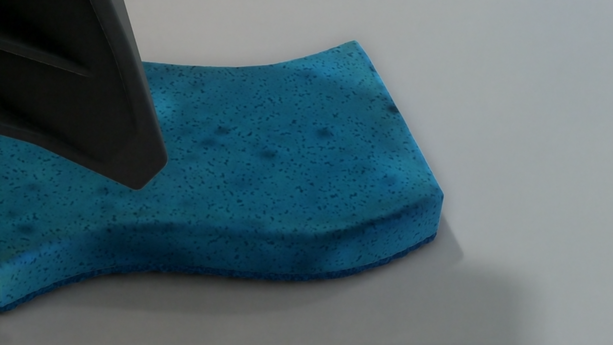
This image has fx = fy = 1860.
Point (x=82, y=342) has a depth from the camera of 0.428 m.
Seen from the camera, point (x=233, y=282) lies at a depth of 0.445 m.
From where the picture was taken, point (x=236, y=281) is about 0.445 m away.
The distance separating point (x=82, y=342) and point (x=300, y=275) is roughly 0.055 m.
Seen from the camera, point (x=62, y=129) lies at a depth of 0.411 m.
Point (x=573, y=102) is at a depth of 0.502 m.
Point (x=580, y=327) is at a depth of 0.439 m.
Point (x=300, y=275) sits 0.445 m from the camera.
